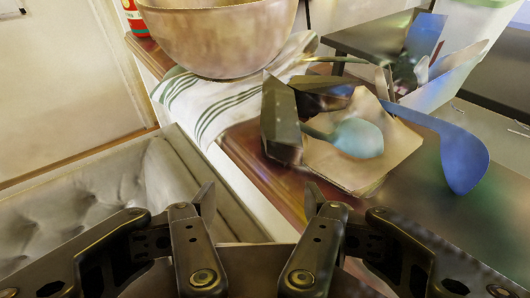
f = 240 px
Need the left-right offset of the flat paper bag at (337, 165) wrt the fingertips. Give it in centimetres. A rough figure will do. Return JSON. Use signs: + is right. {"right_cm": 9}
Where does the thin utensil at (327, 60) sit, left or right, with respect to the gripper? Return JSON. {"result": "right"}
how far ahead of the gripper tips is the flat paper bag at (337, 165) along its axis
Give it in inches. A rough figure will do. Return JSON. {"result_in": 5}
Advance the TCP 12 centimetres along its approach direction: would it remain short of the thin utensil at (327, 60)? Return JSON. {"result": true}
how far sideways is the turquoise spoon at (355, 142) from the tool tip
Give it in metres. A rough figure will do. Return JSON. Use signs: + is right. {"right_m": 0.12}
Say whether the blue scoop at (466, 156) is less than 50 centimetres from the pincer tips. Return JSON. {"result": true}
